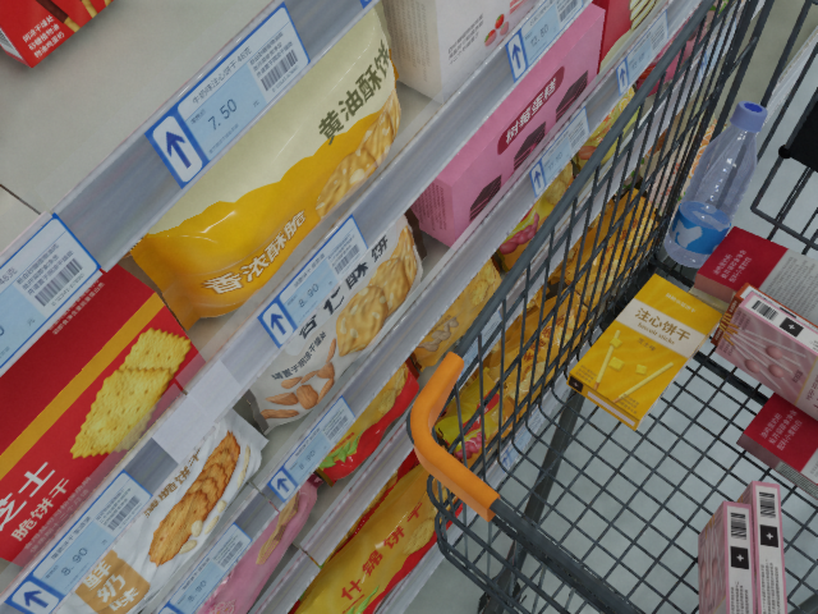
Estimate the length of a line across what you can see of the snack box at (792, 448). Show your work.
Real size ≈ 6.2 cm
Endpoints: (776, 471), (813, 418)
Apparent size = √((813 − 776)² + (471 − 418)²) = 65 px
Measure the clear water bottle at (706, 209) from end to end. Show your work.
Real size ≈ 15.0 cm
Endpoints: (683, 264), (742, 130)
Apparent size = √((742 − 683)² + (264 − 130)²) = 146 px
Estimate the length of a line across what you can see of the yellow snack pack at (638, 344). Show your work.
Real size ≈ 8.2 cm
Endpoints: (611, 323), (678, 375)
Apparent size = √((678 − 611)² + (375 − 323)²) = 85 px
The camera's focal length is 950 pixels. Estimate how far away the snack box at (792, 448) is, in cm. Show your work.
Depth = focal length × real size ÷ apparent size = 950 × 6.2 ÷ 65 = 90.6 cm
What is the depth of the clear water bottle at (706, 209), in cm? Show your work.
Depth = focal length × real size ÷ apparent size = 950 × 15.0 ÷ 146 = 97.6 cm
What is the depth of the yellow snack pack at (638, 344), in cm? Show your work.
Depth = focal length × real size ÷ apparent size = 950 × 8.2 ÷ 85 = 91.6 cm
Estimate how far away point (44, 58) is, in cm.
45.3
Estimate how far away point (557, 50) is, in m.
0.816
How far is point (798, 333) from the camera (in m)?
0.844
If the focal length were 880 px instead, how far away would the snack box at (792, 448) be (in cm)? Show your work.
Depth = focal length × real size ÷ apparent size = 880 × 6.2 ÷ 65 = 83.9 cm
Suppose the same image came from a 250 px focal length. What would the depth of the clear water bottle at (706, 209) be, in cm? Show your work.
Depth = focal length × real size ÷ apparent size = 250 × 15.0 ÷ 146 = 25.7 cm
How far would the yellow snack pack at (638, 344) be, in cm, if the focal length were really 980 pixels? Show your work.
Depth = focal length × real size ÷ apparent size = 980 × 8.2 ÷ 85 = 94.5 cm
